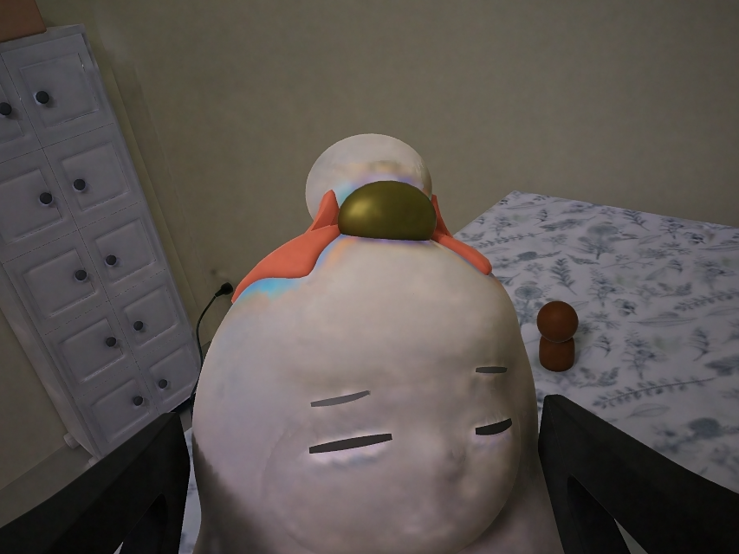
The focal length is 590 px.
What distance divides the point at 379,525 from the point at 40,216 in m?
1.40

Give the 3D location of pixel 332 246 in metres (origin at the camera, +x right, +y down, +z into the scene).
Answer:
(-0.006, -0.005, 0.097)

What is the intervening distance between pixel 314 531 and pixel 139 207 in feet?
4.89

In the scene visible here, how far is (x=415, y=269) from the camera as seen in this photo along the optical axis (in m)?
0.10

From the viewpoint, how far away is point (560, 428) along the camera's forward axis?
0.10 metres

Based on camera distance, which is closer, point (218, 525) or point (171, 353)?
point (218, 525)

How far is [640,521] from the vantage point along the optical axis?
0.253 ft

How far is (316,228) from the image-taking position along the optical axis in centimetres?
10.1

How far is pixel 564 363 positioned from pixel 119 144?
1.20 m

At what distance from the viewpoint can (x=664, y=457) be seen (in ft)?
0.27

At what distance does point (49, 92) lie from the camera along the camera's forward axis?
1.23 metres

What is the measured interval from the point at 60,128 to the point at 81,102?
75 mm

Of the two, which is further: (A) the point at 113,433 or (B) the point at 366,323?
(A) the point at 113,433

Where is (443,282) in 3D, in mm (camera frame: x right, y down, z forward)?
(12, 1, 95)

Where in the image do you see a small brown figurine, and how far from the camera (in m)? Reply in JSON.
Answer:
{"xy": [551, 356], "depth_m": 0.544}

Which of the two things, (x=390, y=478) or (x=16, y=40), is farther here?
(x=16, y=40)

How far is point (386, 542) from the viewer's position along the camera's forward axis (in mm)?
89

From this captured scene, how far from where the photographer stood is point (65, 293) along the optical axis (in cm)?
135.6
